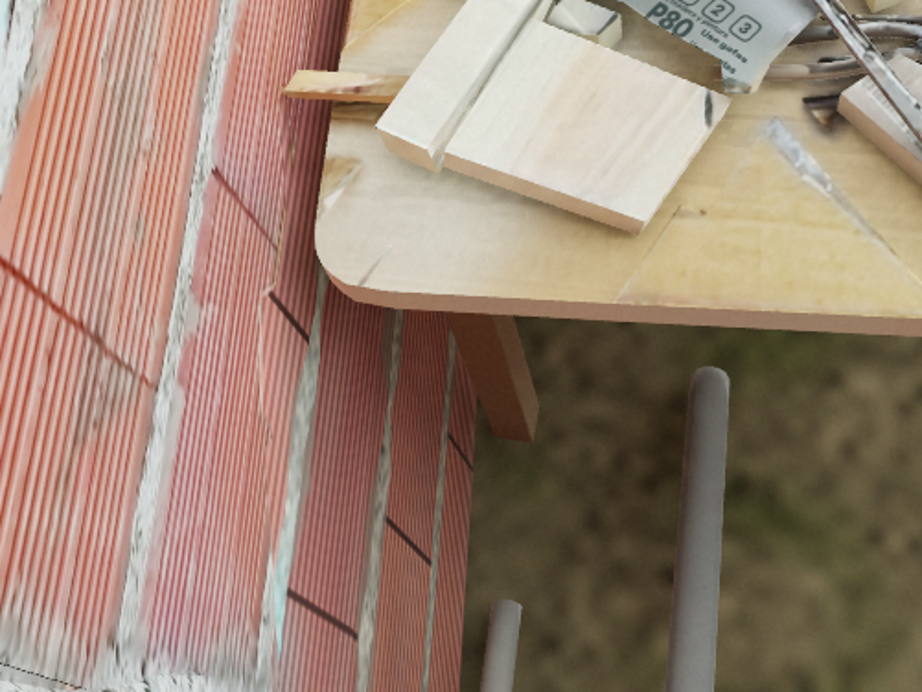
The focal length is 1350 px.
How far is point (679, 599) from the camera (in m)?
1.364
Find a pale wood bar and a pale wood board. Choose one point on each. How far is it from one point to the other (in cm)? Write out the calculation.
Pale wood bar: pixel (416, 105), depth ≈ 91.2 cm
Pale wood board: pixel (560, 138), depth ≈ 90.7 cm
Difference in the image plane ≈ 9.9 cm
Depth difference = 91.2 - 90.7 = 0.5 cm
Total distance = √(difference in the image plane² + depth difference²) = √(9.9² + 0.5²) = 9.9 cm
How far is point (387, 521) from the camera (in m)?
1.237
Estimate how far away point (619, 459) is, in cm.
161.0
